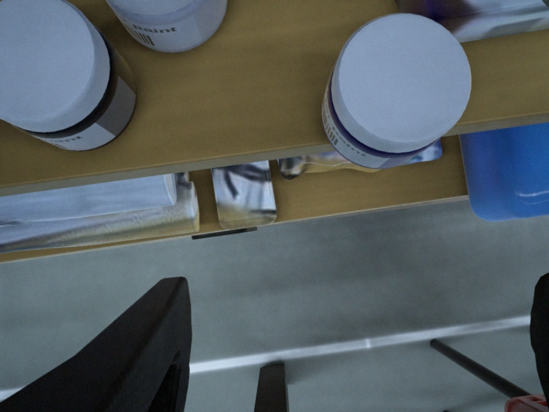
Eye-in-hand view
the spot at (74, 37) separation from fingertips:
14cm
the spot at (502, 5) along-axis distance ahead of gripper:
13cm
the spot at (502, 5) L/R of the jaws:
right
L/R of the spot at (501, 135) w.r.t. gripper:
right
